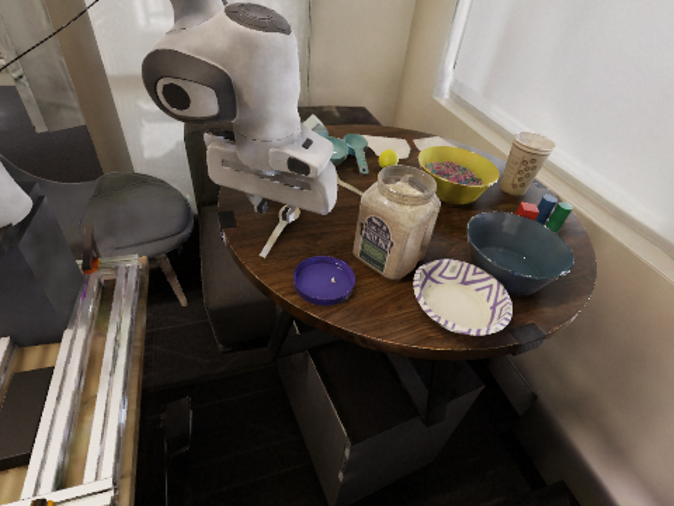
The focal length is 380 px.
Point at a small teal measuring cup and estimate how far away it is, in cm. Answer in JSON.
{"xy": [354, 139], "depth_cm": 95.6}
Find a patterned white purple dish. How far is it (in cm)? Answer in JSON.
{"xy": [462, 301], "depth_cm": 59.9}
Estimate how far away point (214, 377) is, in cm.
159.9
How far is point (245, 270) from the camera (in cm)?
61.1
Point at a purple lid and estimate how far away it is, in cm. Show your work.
Position in the image: (323, 288)
Opposite edges: (293, 281), (354, 281)
Size in the image = 354 - 293 = 61 px
True size: about 9.6 cm
Distance from the camera = focal length * true size / size in the image = 380 * 9.6 / 61 = 59.8 cm
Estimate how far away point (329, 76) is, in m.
2.07
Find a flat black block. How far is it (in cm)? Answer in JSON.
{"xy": [34, 391], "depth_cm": 62.3}
